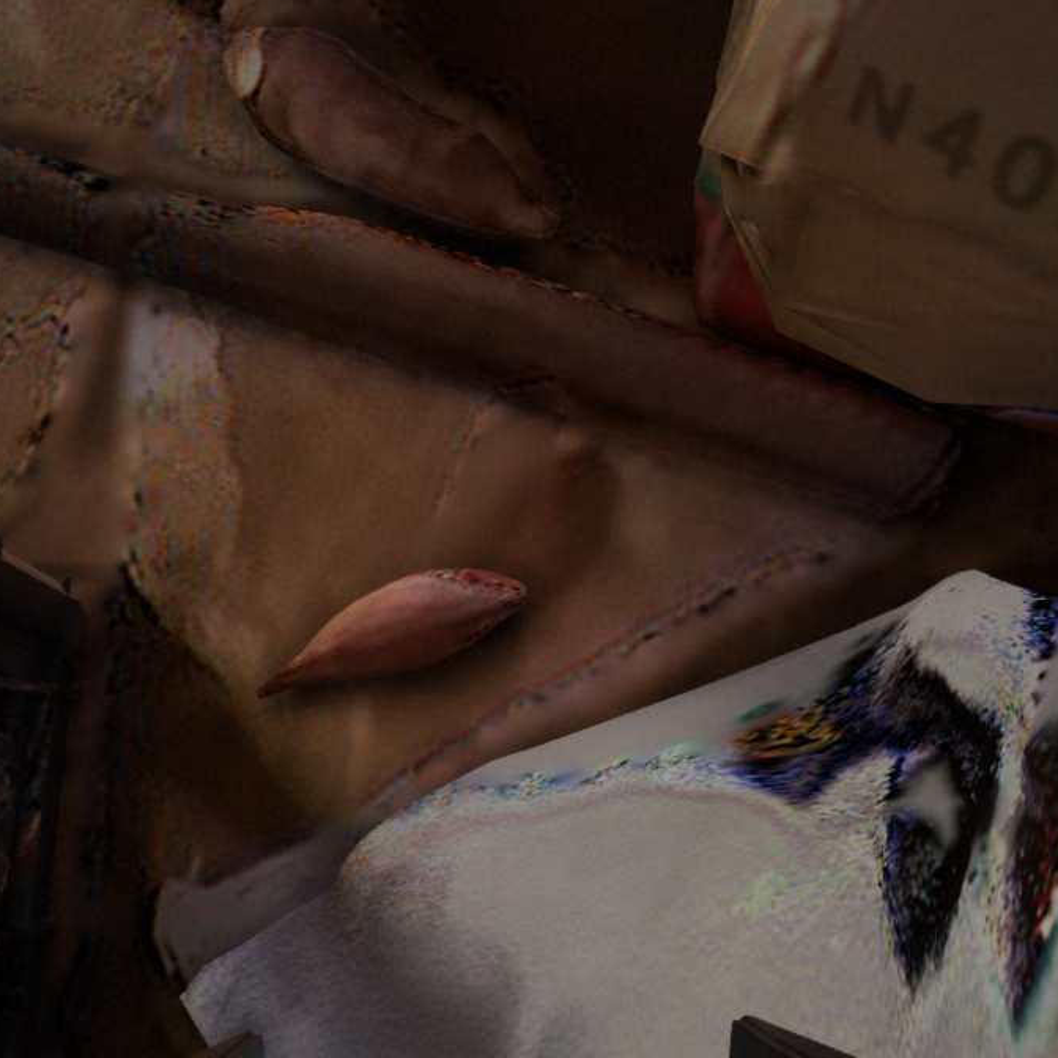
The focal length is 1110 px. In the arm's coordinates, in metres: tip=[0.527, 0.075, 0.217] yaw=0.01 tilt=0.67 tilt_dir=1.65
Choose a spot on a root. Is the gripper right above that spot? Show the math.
Root: pixel (479, 599)
Going straight down, the gripper lands at: (520, 896)
Error right in the image ≈ -0.010 m
Error up in the image ≈ 0.090 m
Image right, in the arm's axes = (cos(yaw), sin(yaw)) = (cos(0.01), sin(0.01)) = (1.000, 0.010)
Image up, in the arm's axes = (-sin(yaw), cos(yaw)) = (-0.010, 1.000)
Move = error right × image right + error up × image up = -0.010 × (1.000, 0.010) + 0.090 × (-0.010, 1.000) = (-0.011, 0.090) m
Goal = tip + move = (0.527, 0.075) + (-0.011, 0.090) = (0.516, 0.165) m
Length of the move = √((-0.011)² + 0.090²) = 0.091 m
Lined up (within 0.02 m)? 0.091 ≥ 0.02, so no
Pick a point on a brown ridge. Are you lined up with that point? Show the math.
Brown ridge: pixel (314, 273)
Going straight down, the gripper lands at: (520, 896)
Error right in the image ≈ -0.066 m
Error up in the image ≈ 0.211 m
Image right, in the arm's axes = (cos(yaw), sin(yaw)) = (cos(0.01), sin(0.01)) = (1.000, 0.010)
Image up, in the arm's axes = (-sin(yaw), cos(yaw)) = (-0.010, 1.000)
Move = error right × image right + error up × image up = -0.066 × (1.000, 0.010) + 0.211 × (-0.010, 1.000) = (-0.068, 0.210) m
Goal = tip + move = (0.527, 0.075) + (-0.068, 0.210) = (0.459, 0.285) m
Length of the move = √((-0.068)² + 0.210²) = 0.221 m
Lined up (within 0.02 m)? 0.221 ≥ 0.02, so no
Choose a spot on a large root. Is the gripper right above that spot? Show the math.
Large root: pixel (403, 166)
Going straight down, the gripper lands at: (520, 896)
Error right in the image ≈ -0.032 m
Error up in the image ≈ 0.244 m
Image right, in the arm's axes = (cos(yaw), sin(yaw)) = (cos(0.01), sin(0.01)) = (1.000, 0.010)
Image up, in the arm's axes = (-sin(yaw), cos(yaw)) = (-0.010, 1.000)
Move = error right × image right + error up × image up = -0.032 × (1.000, 0.010) + 0.244 × (-0.010, 1.000) = (-0.034, 0.244) m
Goal = tip + move = (0.527, 0.075) + (-0.034, 0.244) = (0.493, 0.319) m
Length of the move = √((-0.034)² + 0.244²) = 0.246 m
Lined up (within 0.02 m)? 0.246 ≥ 0.02, so no
